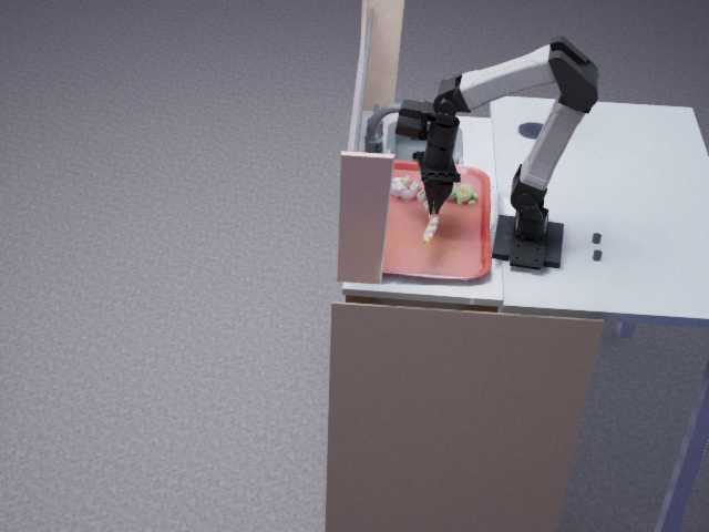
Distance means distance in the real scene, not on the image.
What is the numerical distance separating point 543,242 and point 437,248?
0.220m

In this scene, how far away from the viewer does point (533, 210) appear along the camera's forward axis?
226.4 cm

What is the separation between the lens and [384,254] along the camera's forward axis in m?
2.313

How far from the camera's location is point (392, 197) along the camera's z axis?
247.2 centimetres

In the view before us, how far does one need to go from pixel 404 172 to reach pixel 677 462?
35.37 inches

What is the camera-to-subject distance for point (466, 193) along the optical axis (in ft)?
8.035

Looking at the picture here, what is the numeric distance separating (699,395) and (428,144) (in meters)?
0.798

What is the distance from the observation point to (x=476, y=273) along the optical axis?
7.464 feet

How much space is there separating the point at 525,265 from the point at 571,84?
394mm

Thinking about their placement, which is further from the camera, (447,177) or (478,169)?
(478,169)

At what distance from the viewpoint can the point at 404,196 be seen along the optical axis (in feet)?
8.058

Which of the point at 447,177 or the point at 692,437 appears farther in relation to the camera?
the point at 692,437

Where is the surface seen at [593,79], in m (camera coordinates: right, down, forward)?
(0.443, -0.347, 2.093)

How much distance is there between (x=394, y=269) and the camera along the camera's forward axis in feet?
7.463

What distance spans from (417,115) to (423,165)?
11.5cm

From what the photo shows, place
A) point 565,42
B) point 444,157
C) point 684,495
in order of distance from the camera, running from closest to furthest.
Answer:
1. point 565,42
2. point 444,157
3. point 684,495

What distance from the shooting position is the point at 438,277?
223.8cm

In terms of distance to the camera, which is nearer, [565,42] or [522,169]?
[565,42]

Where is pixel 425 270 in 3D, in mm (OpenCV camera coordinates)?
(144, 10, 2275)

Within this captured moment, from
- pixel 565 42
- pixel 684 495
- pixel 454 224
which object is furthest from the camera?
pixel 684 495

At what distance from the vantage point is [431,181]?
2.259 m

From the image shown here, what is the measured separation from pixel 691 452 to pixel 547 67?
0.953m

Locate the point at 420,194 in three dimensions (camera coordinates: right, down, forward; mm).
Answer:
(138, -150, 2359)
